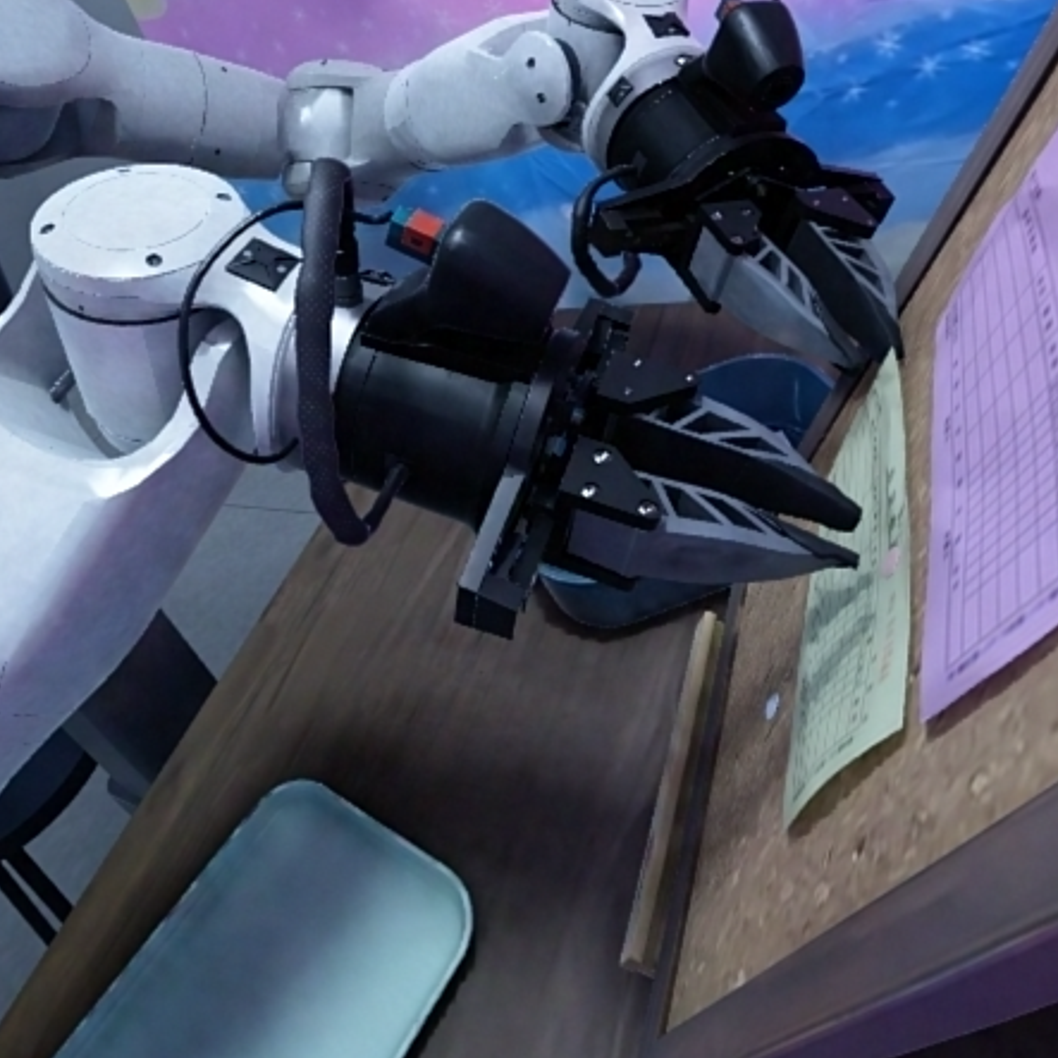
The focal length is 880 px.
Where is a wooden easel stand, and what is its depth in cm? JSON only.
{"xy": [657, 884], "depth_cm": 40.9}
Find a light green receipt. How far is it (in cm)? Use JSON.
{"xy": [839, 603], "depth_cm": 31.5}
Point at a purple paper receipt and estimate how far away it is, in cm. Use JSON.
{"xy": [1035, 478], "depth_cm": 20.8}
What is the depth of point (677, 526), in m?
0.27
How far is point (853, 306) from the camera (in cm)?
36.9
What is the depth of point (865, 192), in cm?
41.8
